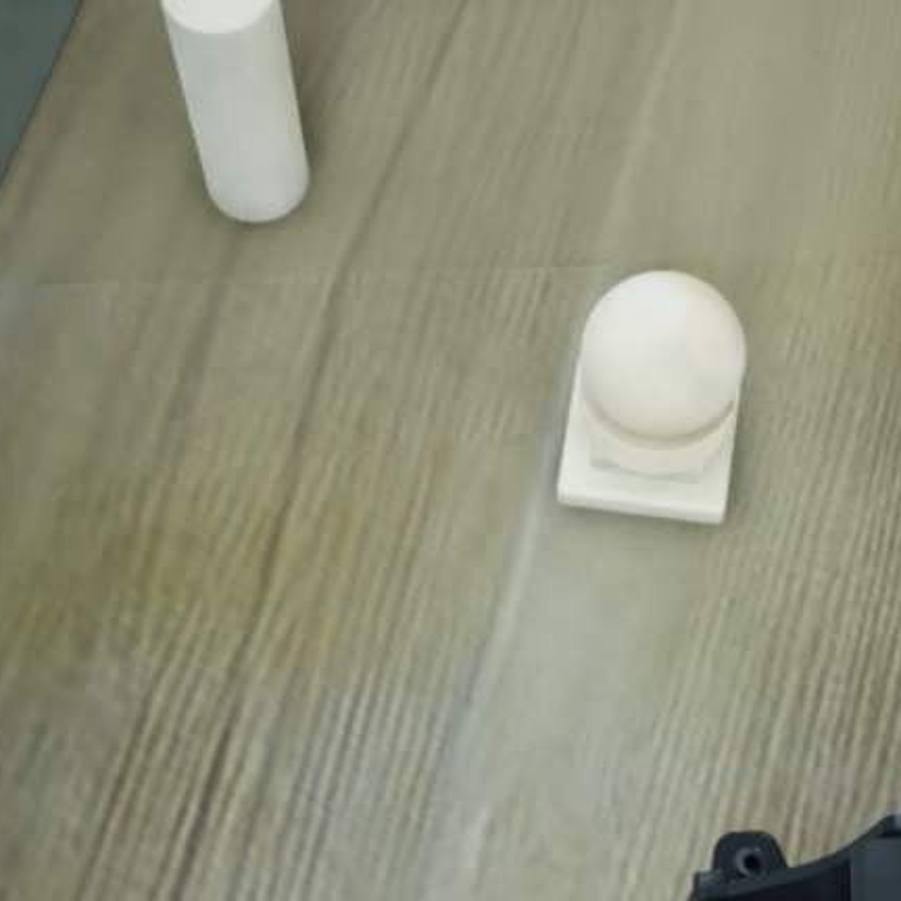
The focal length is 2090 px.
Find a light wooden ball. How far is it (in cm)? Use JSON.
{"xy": [666, 357], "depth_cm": 49.9}
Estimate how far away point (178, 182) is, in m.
0.597
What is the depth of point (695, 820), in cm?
52.7
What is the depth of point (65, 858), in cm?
51.6
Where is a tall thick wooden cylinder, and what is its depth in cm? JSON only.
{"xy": [251, 84], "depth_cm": 53.4}
